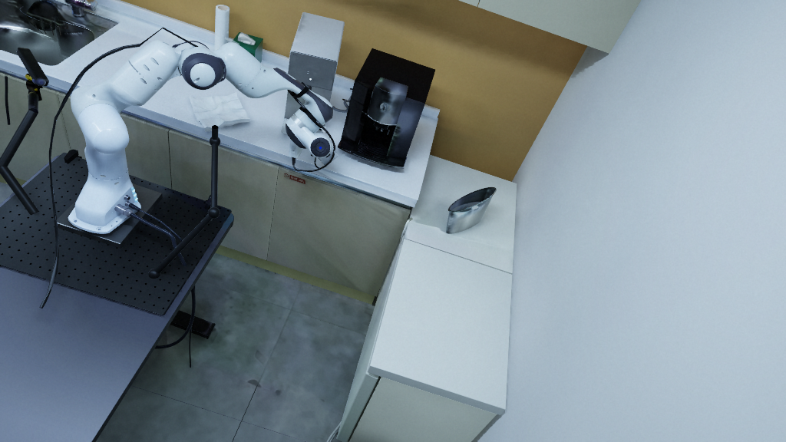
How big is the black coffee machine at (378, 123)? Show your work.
Actual size ≈ 46.2 cm
Opposite edges: (366, 161), (401, 57)
Size in the image = √((401 − 366)² + (161 − 57)²) = 110 px
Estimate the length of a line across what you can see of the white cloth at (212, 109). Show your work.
Actual size ≈ 19.6 cm
Opposite edges: (194, 114), (241, 103)
Size in the image = √((241 − 194)² + (114 − 103)²) = 48 px
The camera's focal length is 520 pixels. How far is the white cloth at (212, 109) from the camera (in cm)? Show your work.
Distance = focal length × actual size ÷ size in the image = 520 × 19.6 ÷ 48 = 212.3 cm
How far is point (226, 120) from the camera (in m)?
2.08
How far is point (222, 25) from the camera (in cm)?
233.4
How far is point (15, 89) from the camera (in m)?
2.14
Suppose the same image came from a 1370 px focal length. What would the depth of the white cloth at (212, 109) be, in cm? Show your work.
Distance = focal length × actual size ÷ size in the image = 1370 × 19.6 ÷ 48 = 559.4 cm
